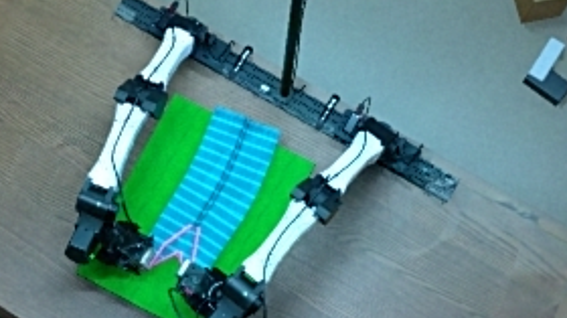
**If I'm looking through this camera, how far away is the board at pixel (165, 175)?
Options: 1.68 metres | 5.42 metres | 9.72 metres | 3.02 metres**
3.02 metres

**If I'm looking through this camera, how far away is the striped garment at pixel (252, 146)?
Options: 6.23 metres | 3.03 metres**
3.03 metres

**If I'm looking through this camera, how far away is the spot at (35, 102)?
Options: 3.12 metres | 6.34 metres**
3.12 metres

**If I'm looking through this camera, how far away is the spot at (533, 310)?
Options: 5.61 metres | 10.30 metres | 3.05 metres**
3.05 metres

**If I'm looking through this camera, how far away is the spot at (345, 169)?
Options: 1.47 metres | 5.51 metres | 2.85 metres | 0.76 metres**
2.85 metres

